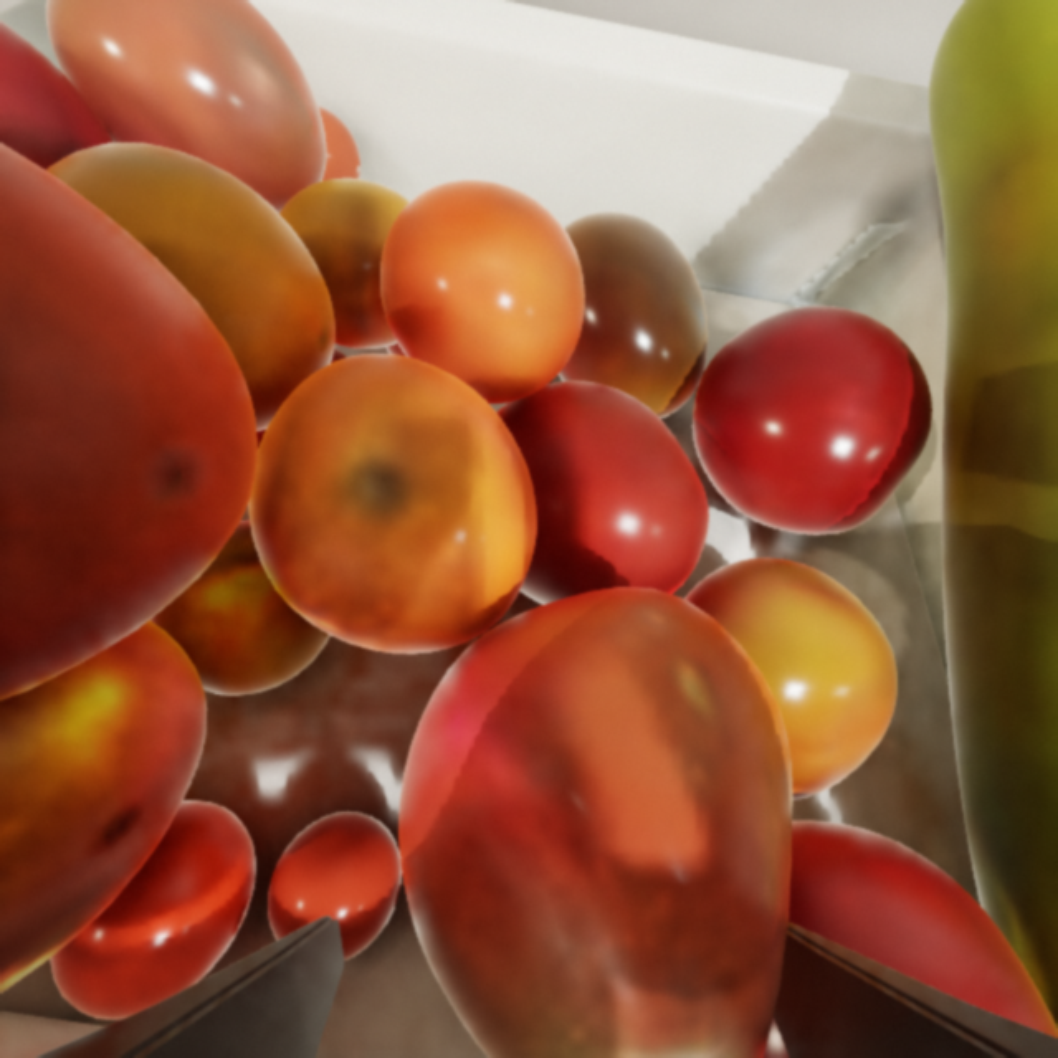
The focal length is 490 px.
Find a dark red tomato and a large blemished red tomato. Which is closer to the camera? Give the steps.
Dark red tomato: at (819, 447), depth ~ 15.3 cm
Large blemished red tomato: at (554, 764), depth ~ 6.0 cm
Compare the depths: 6.0 < 15.3
Answer: large blemished red tomato
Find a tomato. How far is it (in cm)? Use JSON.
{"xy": [407, 498], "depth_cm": 8.2}
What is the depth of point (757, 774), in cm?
6.4
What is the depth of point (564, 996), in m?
0.062
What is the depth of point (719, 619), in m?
0.120
